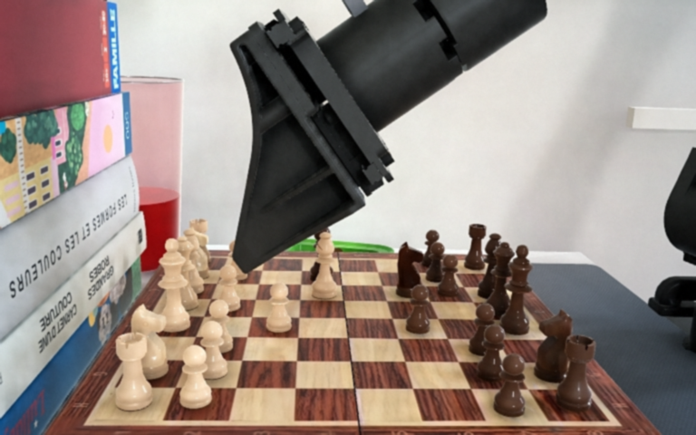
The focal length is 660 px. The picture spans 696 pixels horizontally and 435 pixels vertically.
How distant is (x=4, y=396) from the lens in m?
0.298

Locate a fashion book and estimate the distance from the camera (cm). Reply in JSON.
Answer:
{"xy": [24, 355], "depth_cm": 31.9}

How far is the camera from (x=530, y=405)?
0.330 meters

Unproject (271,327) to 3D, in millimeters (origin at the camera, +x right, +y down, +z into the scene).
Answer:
(-47, 67, 403)

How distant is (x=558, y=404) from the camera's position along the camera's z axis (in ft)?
1.084

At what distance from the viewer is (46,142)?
35.4cm

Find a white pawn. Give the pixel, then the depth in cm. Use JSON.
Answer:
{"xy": [277, 299], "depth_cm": 40.1}

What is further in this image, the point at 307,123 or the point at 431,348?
the point at 431,348

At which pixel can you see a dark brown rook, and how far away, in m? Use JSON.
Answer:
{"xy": [576, 396], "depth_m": 0.323}

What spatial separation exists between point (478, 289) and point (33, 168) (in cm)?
30.1

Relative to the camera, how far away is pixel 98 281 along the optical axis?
0.425 m

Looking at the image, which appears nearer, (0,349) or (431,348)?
(0,349)

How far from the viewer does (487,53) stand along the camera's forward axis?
0.333 m

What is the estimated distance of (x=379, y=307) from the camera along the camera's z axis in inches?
17.60

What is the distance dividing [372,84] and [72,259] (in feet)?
0.672

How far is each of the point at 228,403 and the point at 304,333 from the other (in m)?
0.089

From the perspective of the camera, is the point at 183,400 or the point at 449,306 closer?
the point at 183,400

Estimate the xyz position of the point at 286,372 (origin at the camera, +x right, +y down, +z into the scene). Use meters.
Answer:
(-0.033, 0.083, 0.354)

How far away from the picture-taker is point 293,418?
1.021ft

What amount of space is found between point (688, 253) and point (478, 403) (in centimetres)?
22.1
